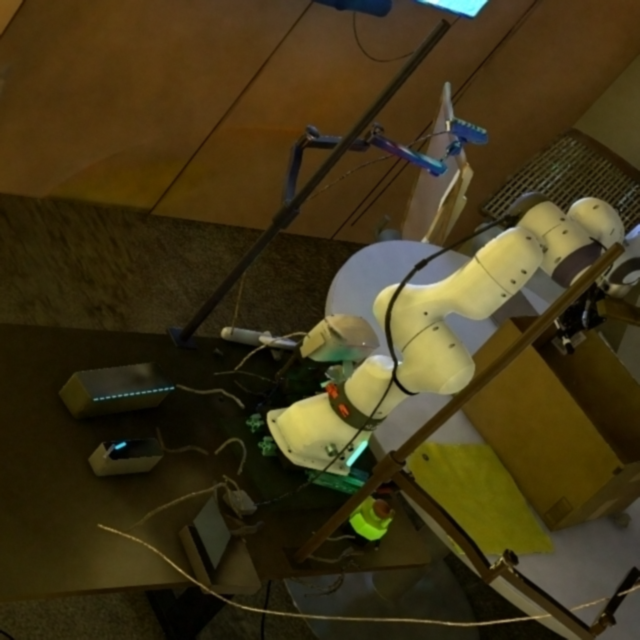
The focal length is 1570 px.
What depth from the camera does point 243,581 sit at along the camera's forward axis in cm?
289.2

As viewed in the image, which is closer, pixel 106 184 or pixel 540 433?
pixel 540 433

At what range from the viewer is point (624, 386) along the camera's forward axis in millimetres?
4018

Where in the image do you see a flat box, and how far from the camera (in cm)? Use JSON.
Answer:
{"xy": [235, 566], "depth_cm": 290.6}

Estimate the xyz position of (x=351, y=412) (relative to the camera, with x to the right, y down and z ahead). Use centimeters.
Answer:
(6.4, 18.9, 321.0)

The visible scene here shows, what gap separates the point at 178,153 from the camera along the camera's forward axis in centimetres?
490.2

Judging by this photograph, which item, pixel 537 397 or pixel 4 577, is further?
pixel 537 397

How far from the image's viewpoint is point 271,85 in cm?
485.4

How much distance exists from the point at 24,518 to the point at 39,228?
6.811ft

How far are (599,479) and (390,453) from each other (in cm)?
94.3

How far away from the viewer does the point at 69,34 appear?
4265 mm

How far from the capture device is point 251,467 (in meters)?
3.171

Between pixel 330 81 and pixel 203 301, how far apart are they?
805 mm

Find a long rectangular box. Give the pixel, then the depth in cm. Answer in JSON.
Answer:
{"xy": [98, 396], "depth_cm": 294.5}

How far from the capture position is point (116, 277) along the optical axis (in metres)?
4.725

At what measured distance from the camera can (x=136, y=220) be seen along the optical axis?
501.2 centimetres

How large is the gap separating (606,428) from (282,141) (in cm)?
162.5

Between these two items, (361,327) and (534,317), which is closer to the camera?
(361,327)

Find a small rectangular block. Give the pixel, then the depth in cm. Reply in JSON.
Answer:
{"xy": [120, 460], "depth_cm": 288.6}

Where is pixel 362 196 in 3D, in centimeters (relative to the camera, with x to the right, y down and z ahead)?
(15.1, -44.0, 559.7)
